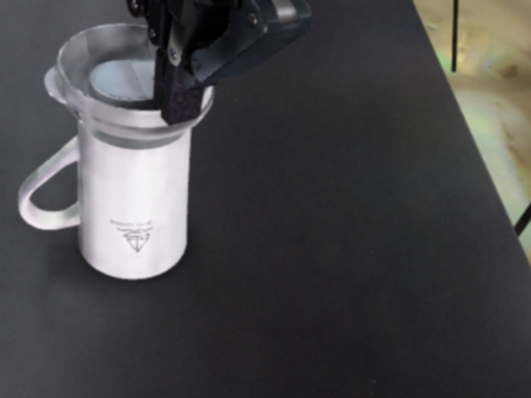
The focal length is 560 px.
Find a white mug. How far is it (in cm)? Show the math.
Location: (116, 226)
Edge pixels: (18, 194), (186, 205)
Span in pixels = sqrt((186 - 18)**2 + (205 - 194)**2) = 168 px
Actual span ~ 11.4 cm
Distance = focal length * actual span / span in pixels = 560 * 11.4 / 168 = 38.0 cm
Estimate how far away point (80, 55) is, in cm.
33.7
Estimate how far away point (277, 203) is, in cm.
51.7
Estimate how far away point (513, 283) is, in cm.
51.2
